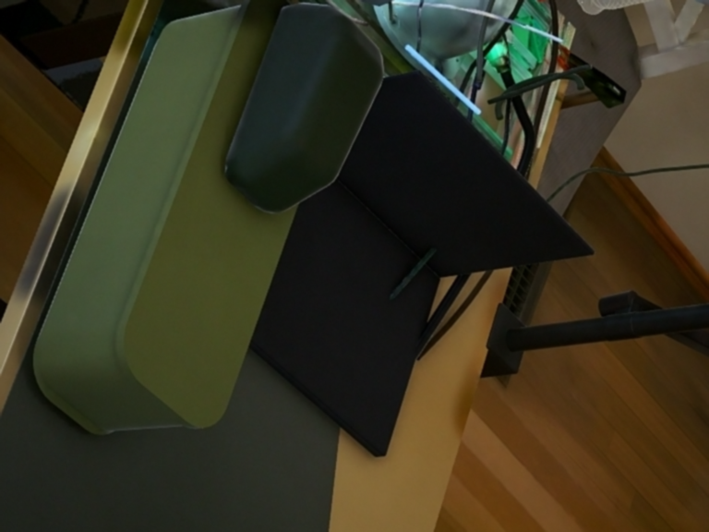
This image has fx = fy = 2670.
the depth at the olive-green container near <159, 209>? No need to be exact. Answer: 2.4 meters.
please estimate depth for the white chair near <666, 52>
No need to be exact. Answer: 3.7 meters.
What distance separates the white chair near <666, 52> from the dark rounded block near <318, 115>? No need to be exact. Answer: 1.4 meters.
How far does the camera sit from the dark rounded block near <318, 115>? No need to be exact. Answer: 2.5 meters.
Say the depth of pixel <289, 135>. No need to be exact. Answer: 2.4 meters.
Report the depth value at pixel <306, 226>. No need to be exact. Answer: 2.7 meters.
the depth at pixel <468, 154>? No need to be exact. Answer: 2.7 meters.
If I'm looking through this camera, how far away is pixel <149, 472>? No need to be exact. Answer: 2.5 meters.
